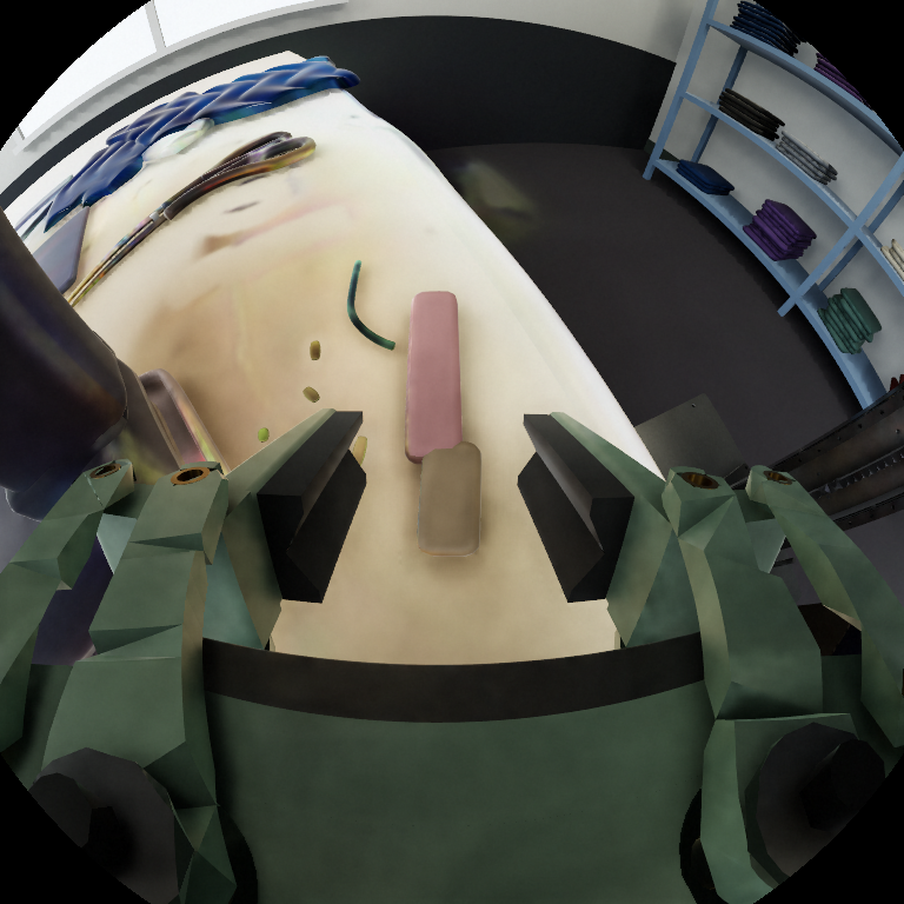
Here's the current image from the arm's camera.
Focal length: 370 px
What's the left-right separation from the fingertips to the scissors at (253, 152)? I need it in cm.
Around 14.8 centimetres left.
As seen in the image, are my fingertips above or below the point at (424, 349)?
The fingertips appear below the point at (424, 349) in the image.
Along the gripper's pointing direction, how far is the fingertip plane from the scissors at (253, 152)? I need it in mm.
That'd be 178 millimetres.
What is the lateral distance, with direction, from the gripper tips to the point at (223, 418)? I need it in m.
It's 0.084 metres left.
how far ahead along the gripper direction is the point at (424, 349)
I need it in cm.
3.4 centimetres more.
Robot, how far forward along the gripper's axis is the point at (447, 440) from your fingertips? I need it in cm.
Roughly 1.1 centimetres ahead of the tips.
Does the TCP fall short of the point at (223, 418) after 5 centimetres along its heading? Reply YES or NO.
NO
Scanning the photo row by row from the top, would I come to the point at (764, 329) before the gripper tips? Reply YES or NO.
YES.
